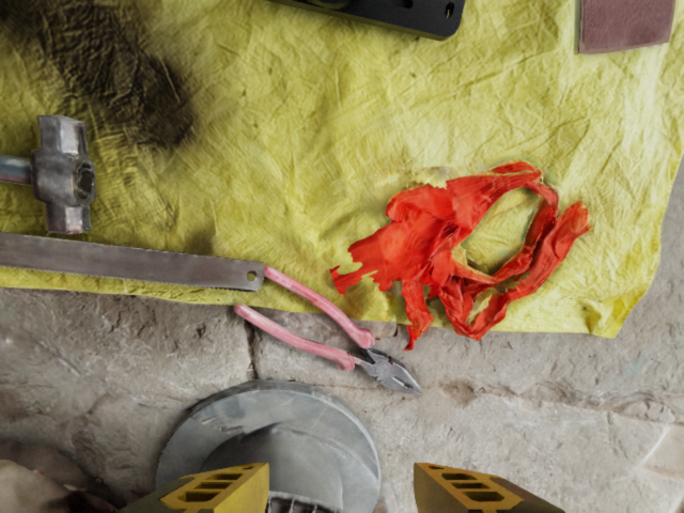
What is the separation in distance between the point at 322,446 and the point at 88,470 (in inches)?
9.83

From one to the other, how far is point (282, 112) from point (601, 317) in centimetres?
36.3

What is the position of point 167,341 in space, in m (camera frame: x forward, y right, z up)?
(0.342, -0.173, -0.084)

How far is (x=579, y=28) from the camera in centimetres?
27.2

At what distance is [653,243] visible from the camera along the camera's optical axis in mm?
321

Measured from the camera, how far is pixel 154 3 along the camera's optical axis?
252 millimetres

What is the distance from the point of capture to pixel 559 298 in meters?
0.34

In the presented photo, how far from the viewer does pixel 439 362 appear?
374 millimetres

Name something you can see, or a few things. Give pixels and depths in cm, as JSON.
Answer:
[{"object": "red handled pliers", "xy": [381, 364], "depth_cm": 35.4}, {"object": "steel hammer", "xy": [63, 168], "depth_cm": 25.5}, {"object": "red cloth", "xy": [406, 258], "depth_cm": 31.1}, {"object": "long saw blade", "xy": [229, 275], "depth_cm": 31.3}]

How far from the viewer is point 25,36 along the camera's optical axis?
253mm

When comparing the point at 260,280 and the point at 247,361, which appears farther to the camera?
the point at 247,361

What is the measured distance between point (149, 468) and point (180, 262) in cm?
24.7

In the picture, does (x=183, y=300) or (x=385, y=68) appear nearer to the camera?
(x=385, y=68)

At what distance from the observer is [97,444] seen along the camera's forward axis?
36.4 cm

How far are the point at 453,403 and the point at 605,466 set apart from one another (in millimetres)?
217

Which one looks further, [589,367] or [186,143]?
[589,367]

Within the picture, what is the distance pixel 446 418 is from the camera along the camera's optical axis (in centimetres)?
39.3

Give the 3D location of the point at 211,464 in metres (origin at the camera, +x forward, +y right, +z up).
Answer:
(0.345, -0.131, -0.208)
